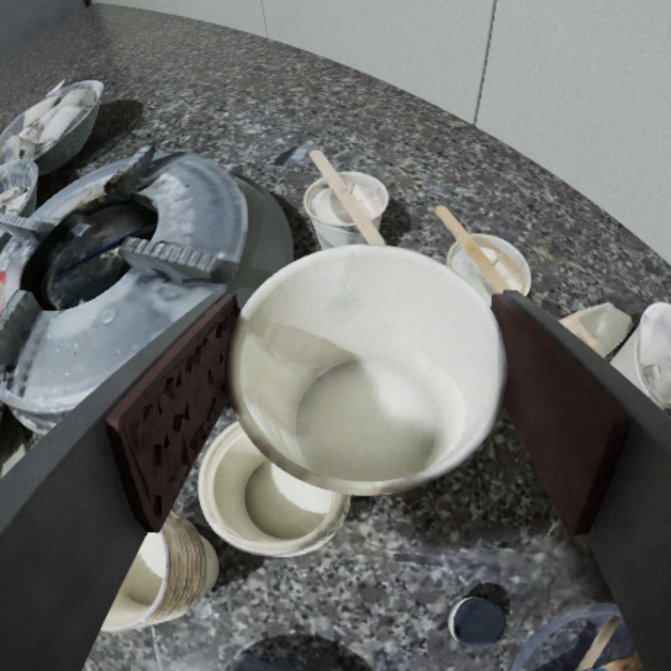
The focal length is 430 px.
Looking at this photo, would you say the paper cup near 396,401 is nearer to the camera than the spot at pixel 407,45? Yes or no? Yes
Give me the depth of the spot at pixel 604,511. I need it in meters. Roughly 0.044 meters
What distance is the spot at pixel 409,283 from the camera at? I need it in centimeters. Roughly 10.2 centimeters
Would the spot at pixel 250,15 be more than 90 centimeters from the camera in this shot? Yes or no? No
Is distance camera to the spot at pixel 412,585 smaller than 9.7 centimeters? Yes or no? No
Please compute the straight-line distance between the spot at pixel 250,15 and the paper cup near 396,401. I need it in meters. Roughly 0.702 meters
